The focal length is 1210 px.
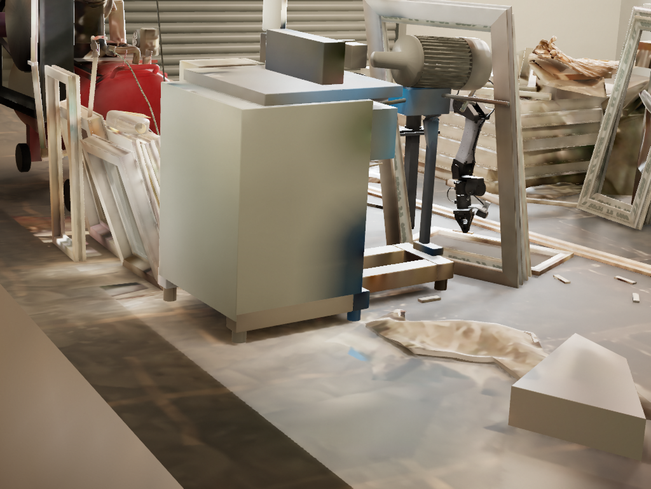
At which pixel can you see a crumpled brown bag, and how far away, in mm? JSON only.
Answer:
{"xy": [569, 81], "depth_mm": 5655}

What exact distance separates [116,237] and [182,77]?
666mm

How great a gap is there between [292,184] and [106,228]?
1295mm

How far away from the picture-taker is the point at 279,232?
3.60m

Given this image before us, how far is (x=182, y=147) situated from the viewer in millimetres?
3736

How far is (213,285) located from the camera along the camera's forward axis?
368.0 centimetres

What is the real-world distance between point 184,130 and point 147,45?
1584 mm

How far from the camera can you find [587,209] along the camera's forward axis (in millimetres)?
5395

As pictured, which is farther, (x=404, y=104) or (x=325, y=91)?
(x=404, y=104)

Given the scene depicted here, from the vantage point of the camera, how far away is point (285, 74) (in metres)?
3.82

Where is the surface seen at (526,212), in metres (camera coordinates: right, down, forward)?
(0.706, -0.113, 4.258)

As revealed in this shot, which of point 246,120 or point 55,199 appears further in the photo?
point 55,199

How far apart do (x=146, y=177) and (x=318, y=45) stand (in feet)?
2.71

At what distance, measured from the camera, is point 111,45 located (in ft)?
16.76

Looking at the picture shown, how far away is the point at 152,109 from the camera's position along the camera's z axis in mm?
4870

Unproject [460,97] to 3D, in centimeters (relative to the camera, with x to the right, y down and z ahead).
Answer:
(45.0, -49.1, 404.7)

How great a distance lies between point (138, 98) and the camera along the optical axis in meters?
4.84

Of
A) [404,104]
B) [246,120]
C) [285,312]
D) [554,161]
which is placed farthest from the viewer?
[554,161]
